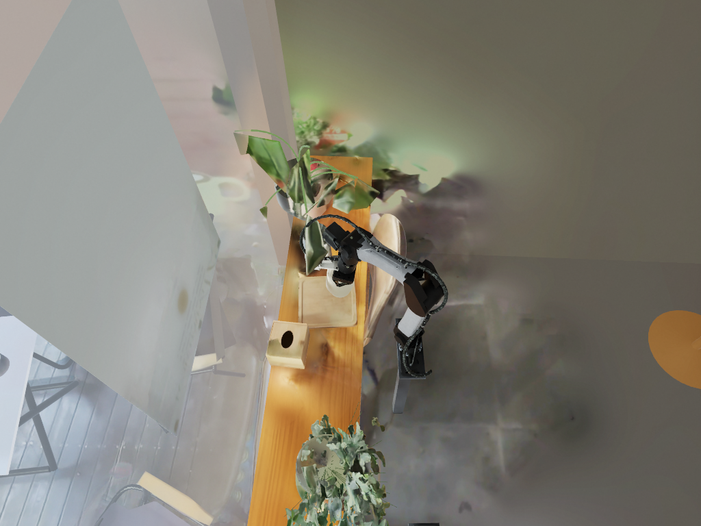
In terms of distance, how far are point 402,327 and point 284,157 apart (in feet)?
2.10

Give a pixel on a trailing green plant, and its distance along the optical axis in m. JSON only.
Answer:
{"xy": [322, 478], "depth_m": 1.289}

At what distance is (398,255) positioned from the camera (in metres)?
1.32

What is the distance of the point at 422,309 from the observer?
1.29m

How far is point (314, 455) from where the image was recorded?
4.327 ft

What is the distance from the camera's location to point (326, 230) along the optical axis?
1464 mm

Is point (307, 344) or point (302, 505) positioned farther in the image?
point (307, 344)

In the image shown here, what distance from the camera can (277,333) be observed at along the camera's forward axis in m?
1.60

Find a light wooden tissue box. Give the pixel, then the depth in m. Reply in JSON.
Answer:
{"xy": [289, 352], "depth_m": 1.566}

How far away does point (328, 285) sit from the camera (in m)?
1.70

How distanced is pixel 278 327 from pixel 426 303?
1.777 feet

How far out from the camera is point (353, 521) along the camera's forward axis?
1.21 metres

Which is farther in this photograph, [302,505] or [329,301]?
[329,301]

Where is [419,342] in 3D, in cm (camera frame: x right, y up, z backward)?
(22.0, -25.0, -159.1)

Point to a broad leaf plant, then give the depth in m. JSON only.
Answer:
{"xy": [292, 178], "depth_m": 1.578}

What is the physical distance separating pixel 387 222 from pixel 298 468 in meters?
0.89

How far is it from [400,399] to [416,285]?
0.96 m

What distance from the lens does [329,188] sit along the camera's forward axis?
159.8cm

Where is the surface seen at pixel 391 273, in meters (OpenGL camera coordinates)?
(0.108, -0.028, -1.334)

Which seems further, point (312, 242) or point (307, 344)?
point (307, 344)
